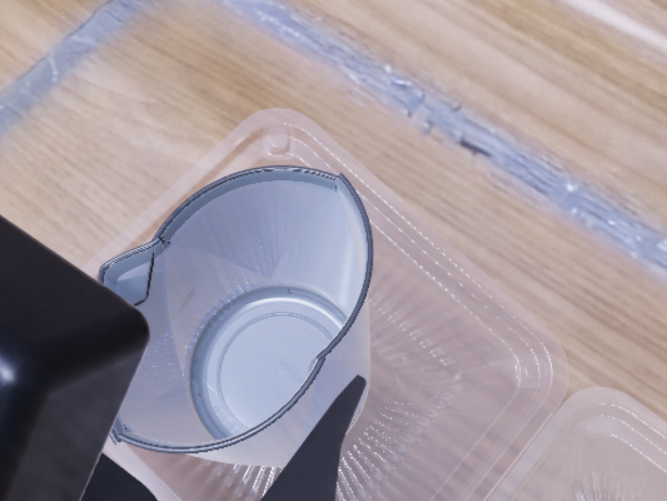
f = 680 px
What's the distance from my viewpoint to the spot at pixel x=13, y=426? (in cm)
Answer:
7
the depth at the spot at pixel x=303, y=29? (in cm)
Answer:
33
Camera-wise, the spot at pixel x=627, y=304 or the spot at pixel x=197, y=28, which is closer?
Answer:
spot at pixel x=627, y=304
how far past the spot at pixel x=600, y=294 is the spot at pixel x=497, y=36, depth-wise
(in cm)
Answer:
5
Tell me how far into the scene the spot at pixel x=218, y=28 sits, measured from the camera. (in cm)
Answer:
34
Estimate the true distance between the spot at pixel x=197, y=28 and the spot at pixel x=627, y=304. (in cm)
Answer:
24
